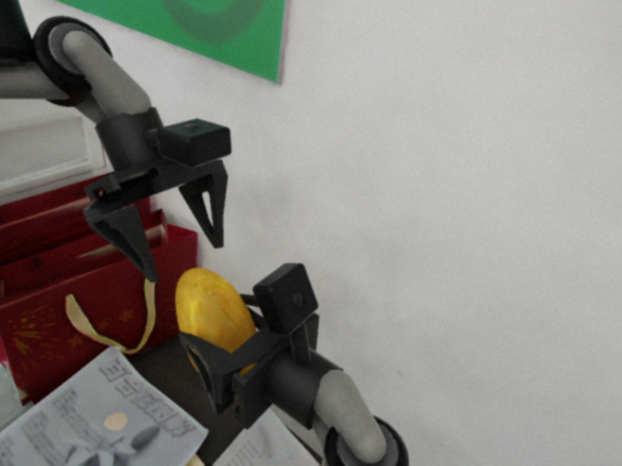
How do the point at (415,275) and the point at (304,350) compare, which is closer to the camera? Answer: the point at (304,350)
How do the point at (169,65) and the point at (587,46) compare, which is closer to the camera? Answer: the point at (587,46)
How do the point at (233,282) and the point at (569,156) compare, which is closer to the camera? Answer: the point at (569,156)
